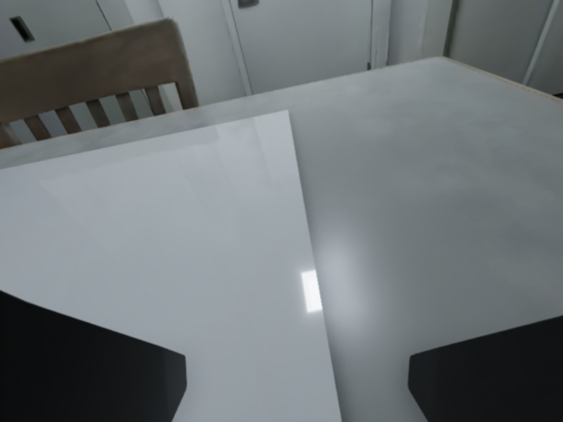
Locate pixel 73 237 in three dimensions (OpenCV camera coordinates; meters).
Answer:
(-0.172, 0.022, 0.215)

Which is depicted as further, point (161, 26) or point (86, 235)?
point (161, 26)

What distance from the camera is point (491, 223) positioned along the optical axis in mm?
155

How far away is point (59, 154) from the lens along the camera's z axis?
0.404m

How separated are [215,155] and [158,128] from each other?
187mm

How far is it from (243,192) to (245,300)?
0.333ft

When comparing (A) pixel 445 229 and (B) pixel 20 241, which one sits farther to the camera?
(B) pixel 20 241

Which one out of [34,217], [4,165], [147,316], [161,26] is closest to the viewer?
[147,316]

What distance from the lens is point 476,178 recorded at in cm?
18.6

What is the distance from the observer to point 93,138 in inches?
17.07

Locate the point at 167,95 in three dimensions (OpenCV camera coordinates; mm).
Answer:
(-696, -705, 1589)

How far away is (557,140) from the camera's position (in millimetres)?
202

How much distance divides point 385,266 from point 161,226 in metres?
0.164

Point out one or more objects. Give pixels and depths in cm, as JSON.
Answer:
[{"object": "wooden chair", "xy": [122, 66], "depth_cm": 49.3}]

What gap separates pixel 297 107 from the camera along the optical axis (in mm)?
362

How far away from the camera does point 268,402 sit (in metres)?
0.103

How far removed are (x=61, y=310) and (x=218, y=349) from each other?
0.363 ft

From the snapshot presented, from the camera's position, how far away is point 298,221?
7.03 inches
